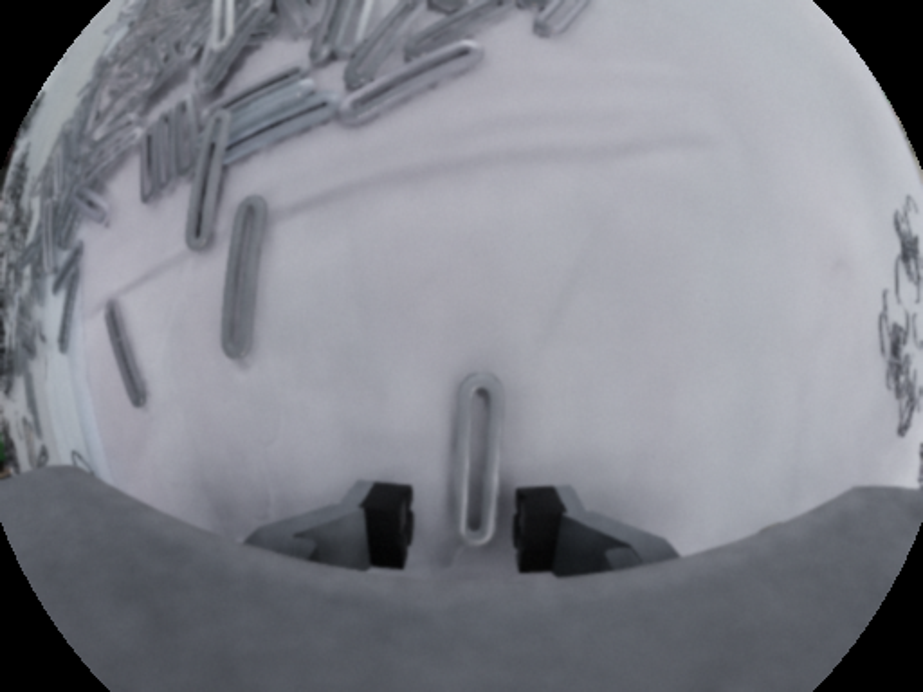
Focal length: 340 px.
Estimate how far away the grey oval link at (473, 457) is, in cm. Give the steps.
Actual span ≈ 1.4 cm
Edges: (454, 457), (500, 459)
Apparent span = √((500 − 454)² + (459 − 457)²) = 46 px
Depth = focal length × actual span / apparent span = 340 × 1.4 / 46 = 10.3 cm
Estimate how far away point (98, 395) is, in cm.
11.1
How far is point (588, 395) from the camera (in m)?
0.101
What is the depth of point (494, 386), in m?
0.097
